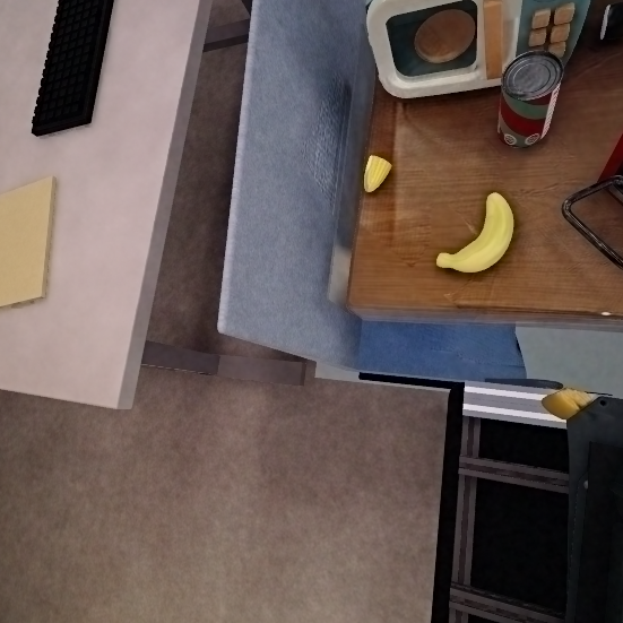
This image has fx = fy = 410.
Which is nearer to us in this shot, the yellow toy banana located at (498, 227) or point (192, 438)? the yellow toy banana located at (498, 227)
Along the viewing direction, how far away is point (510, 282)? 0.447m
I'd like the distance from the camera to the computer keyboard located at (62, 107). 0.713m
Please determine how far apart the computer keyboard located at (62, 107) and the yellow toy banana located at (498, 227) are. 0.724m
